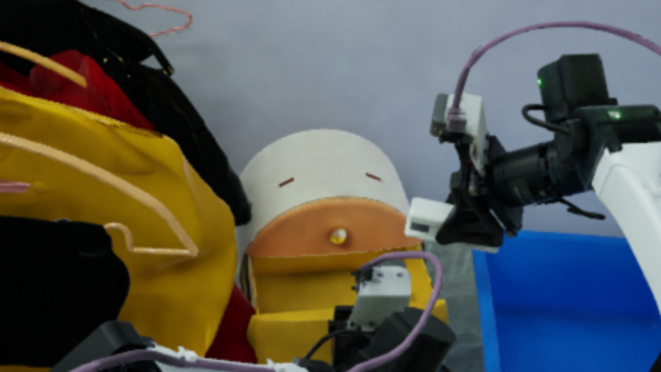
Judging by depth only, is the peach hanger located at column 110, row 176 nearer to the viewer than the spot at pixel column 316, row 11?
yes

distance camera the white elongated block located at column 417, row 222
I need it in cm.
94.9 cm

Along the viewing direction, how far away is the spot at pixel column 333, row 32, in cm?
119.0 cm

